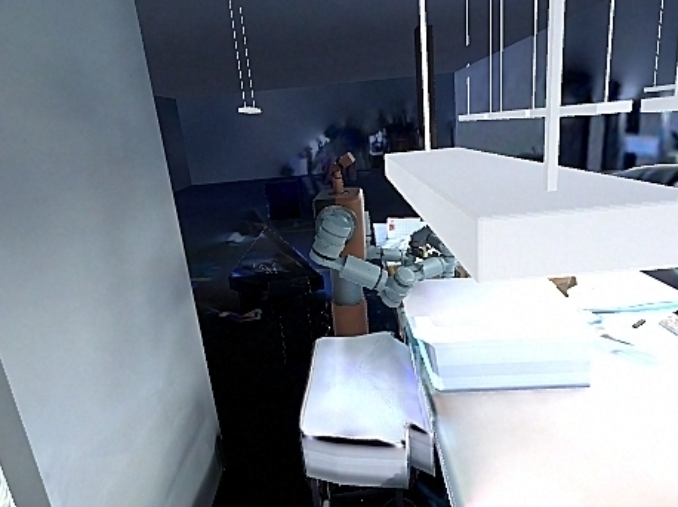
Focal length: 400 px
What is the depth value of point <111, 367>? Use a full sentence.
From the viewpoint of this photo, point <111, 367> is 1.24 m away.
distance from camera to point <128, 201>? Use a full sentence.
The camera sees point <128, 201> at a depth of 1.37 m.
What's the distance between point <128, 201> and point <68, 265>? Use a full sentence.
The distance of point <128, 201> from point <68, 265> is about 0.36 m.
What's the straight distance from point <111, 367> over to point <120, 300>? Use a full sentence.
Going straight from point <111, 367> to point <120, 300> covers 0.20 m.
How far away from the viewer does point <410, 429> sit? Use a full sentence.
The range from the camera to point <410, 429> is 1.23 m.
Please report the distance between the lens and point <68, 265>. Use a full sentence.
In camera coordinates, point <68, 265> has a depth of 1.08 m.
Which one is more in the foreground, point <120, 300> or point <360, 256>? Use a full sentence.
Between point <120, 300> and point <360, 256>, the one that comes first in depth is point <120, 300>.
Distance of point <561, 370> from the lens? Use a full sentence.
The z-distance from the camera to point <561, 370> is 1.26 m.
